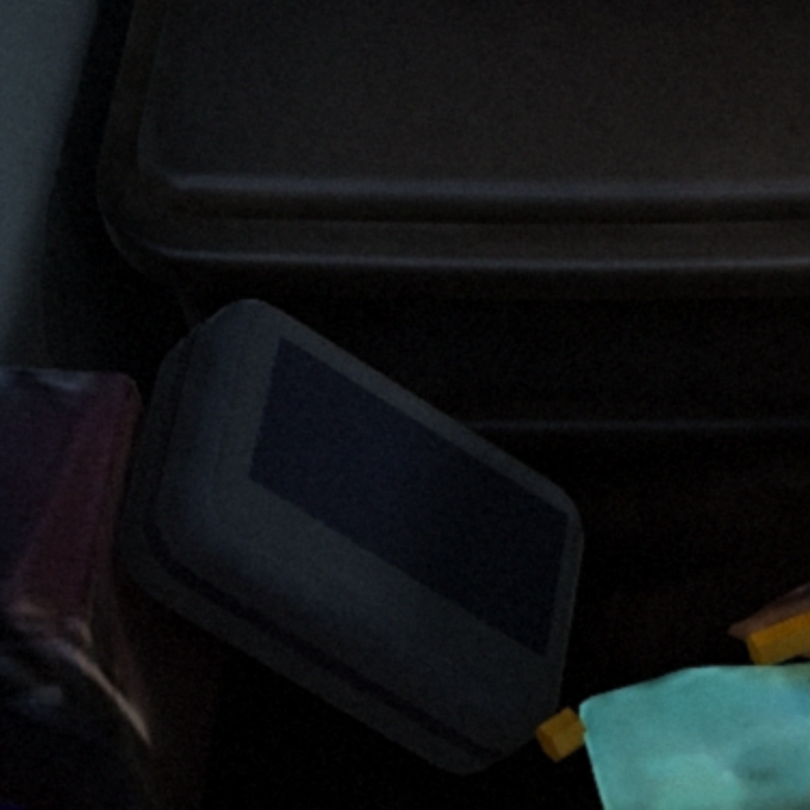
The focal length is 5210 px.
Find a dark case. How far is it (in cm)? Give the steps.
Location: (261, 462)
Edge pixels: (148, 413), (564, 662)
Apparent span = √((564 - 148)² + (662 - 413)²) = 485 px
True span ≈ 14.0 cm
Distance from the camera = focal length · true span / apparent span = 5210 · 14.0 / 485 = 150.4 cm
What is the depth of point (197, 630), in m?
1.536
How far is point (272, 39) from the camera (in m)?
1.655
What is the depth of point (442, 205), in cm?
160.6
